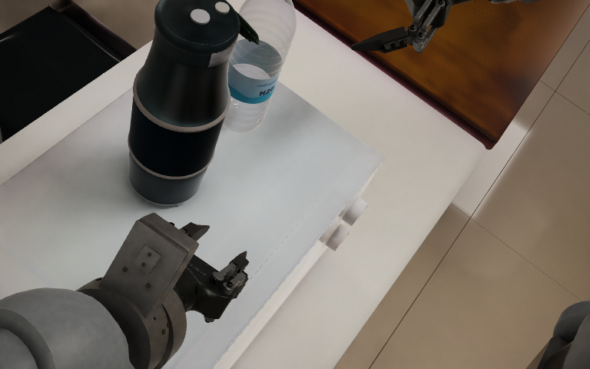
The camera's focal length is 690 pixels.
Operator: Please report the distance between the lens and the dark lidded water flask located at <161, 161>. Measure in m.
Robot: 0.700
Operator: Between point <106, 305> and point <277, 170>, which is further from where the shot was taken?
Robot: point <277, 170>
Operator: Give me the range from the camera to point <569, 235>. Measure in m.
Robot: 2.281
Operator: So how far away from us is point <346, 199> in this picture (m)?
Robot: 0.853
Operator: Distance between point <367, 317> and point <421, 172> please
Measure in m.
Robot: 0.324
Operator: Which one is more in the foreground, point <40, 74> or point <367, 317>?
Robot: point <367, 317>
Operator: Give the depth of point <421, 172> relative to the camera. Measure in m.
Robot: 1.266
